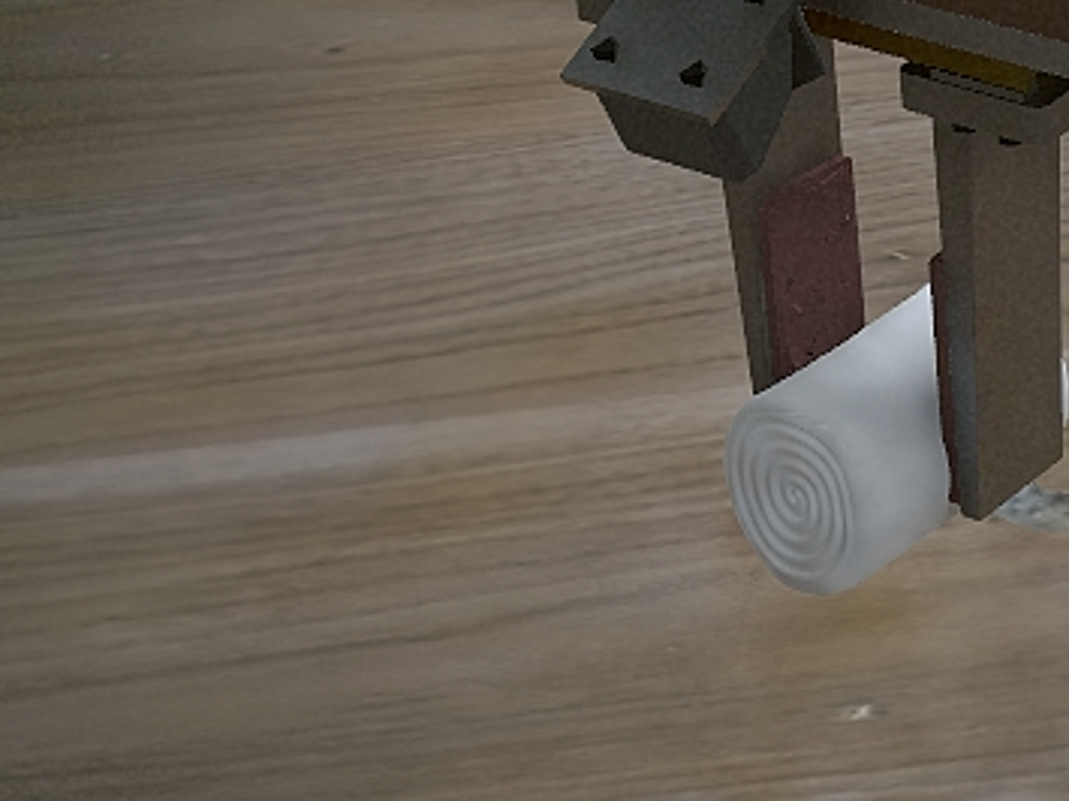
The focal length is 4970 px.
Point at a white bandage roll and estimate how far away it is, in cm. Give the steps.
Pixel: (862, 471)
Edges: (808, 364), (921, 541)
Size in the image = √((921 − 808)² + (541 − 364)²) = 210 px
Physical size ≈ 3.2 cm
Depth = focal length × physical size ÷ size in the image = 4970 × 3.2 ÷ 210 = 75.7 cm
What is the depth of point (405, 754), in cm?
85.4
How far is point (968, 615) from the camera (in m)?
0.878
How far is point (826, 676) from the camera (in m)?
0.866
